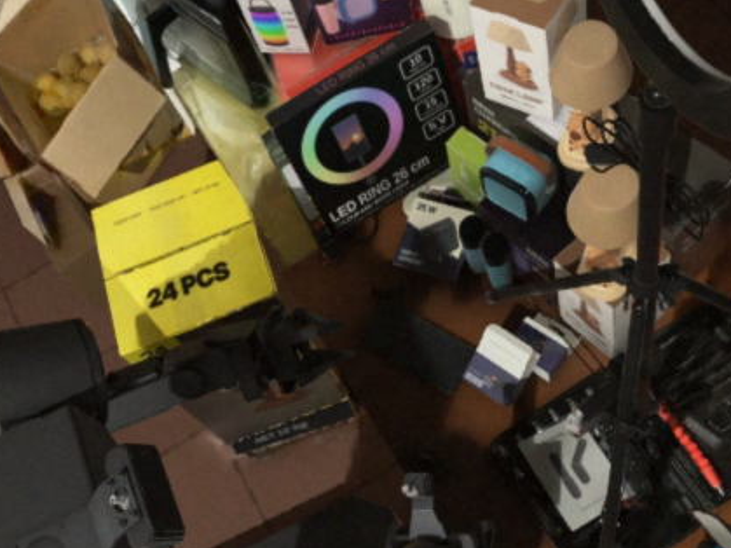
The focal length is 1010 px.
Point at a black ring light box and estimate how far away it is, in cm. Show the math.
Location: (367, 150)
Endpoints: (298, 177), (451, 84)
Size in the image = √((451 − 298)² + (177 − 84)²) = 179 px
Real size ≈ 25.5 cm
Distance = focal length × real size / size in the image = 1010 × 25.5 / 179 = 143.9 cm
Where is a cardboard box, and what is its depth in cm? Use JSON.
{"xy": [119, 126], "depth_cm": 242.0}
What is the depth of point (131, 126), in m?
2.42
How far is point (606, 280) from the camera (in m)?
1.04
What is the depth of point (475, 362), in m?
1.39
